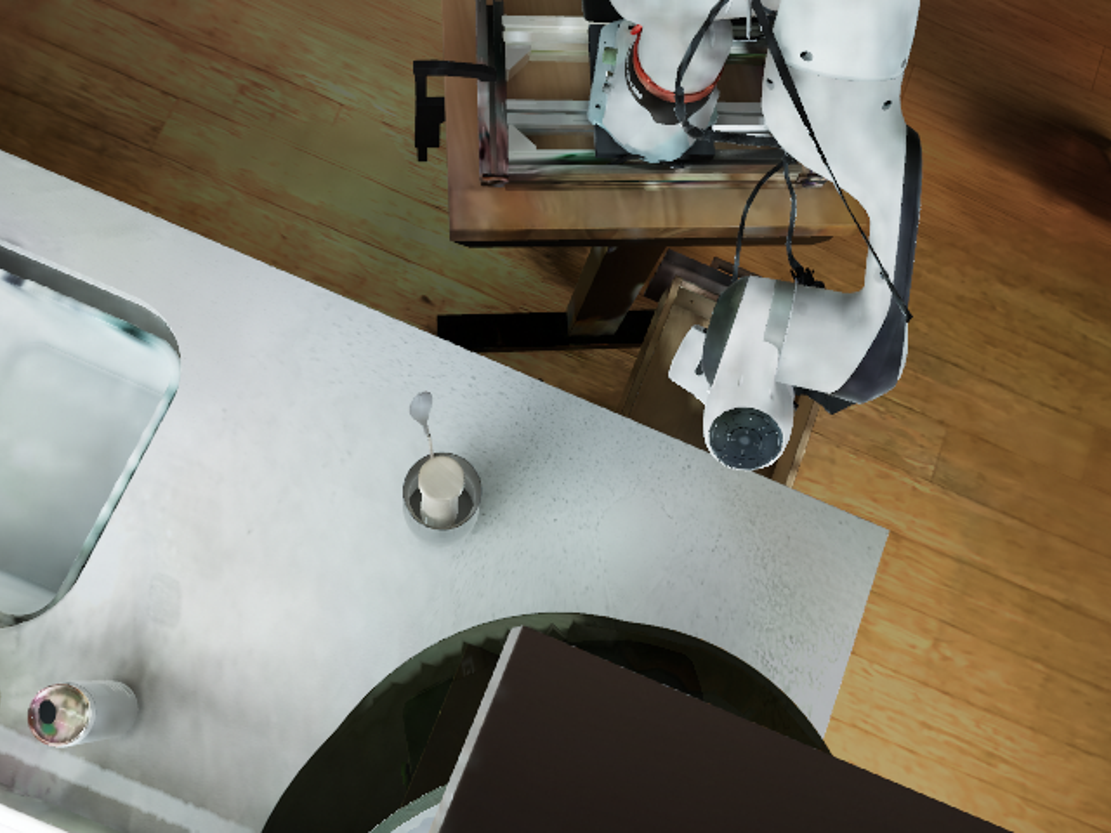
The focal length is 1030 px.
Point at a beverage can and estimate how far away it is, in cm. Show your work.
Pixel: (78, 701)
Endpoints: (82, 682), (84, 742)
Size in the image = sqrt((84 - 82)^2 + (742 - 682)^2) = 60 px
Real size: about 5.4 cm
Distance from the camera = focal length * real size / size in the image = 1030 * 5.4 / 60 = 92.7 cm
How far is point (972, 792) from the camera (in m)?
2.09
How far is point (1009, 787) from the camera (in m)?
2.10
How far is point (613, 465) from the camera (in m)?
1.21
